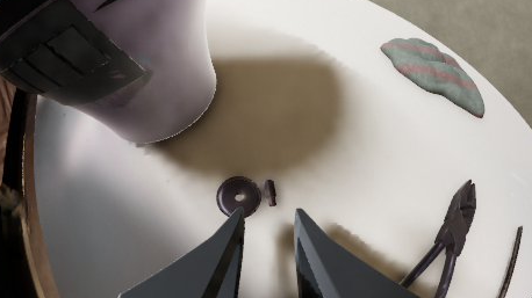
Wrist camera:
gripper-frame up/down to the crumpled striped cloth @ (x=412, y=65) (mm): up: 76
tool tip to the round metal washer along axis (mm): 31
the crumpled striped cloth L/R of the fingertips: right
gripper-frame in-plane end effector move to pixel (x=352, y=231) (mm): right: 57 / down: 31
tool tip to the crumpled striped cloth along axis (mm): 142
